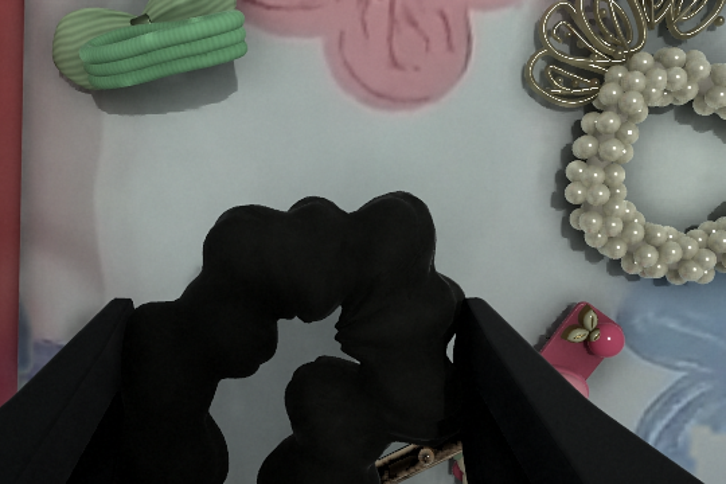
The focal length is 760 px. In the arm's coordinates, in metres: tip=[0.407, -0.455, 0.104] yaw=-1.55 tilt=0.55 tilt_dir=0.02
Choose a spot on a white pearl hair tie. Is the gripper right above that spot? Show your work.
White pearl hair tie: pixel (682, 258)
Spot straight below the gripper: (296, 250)
Offset right in the image ≈ 0.099 m
Offset up in the image ≈ -0.001 m
Image right, in the arm's axes = (cos(yaw), sin(yaw)) = (cos(-1.55), sin(-1.55)) = (0.021, -1.000)
Image up, in the arm's axes = (-sin(yaw), cos(yaw)) = (1.000, 0.021)
Move = offset right × image right + offset up × image up = 0.099 × (0.021, -1.000) + (-0.001) × (1.000, 0.021) = (0.001, -0.099) m
New position = tip + move = (0.407, -0.455) + (0.001, -0.099) = (0.408, -0.554) m
Length of the move = √(0.001² + (-0.099)²) = 0.099 m
Lined up (within 0.02 m)? 0.099 ≥ 0.02, so no
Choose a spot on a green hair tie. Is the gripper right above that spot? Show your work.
Green hair tie: pixel (186, 28)
Spot straight below the gripper: (296, 250)
Offset right in the image ≈ -0.024 m
Offset up in the image ≈ 0.054 m
Image right, in the arm's axes = (cos(yaw), sin(yaw)) = (cos(-1.55), sin(-1.55)) = (0.021, -1.000)
Image up, in the arm's axes = (-sin(yaw), cos(yaw)) = (1.000, 0.021)
Move = offset right × image right + offset up × image up = -0.024 × (0.021, -1.000) + 0.054 × (1.000, 0.021) = (0.053, 0.025) m
New position = tip + move = (0.407, -0.455) + (0.053, 0.025) = (0.460, -0.430) m
Length of the move = √(0.053² + 0.025²) = 0.059 m
Lined up (within 0.02 m)? 0.059 ≥ 0.02, so no
